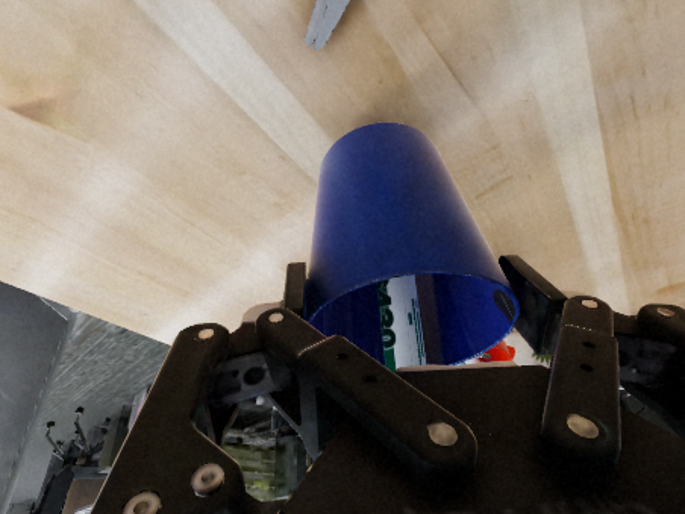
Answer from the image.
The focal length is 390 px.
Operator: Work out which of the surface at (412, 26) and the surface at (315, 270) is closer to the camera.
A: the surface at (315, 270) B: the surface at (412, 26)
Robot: A
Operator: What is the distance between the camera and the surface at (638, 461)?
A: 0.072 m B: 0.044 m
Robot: A
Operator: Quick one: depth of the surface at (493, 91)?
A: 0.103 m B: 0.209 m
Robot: B
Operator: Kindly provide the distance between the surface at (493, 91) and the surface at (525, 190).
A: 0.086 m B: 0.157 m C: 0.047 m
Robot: A
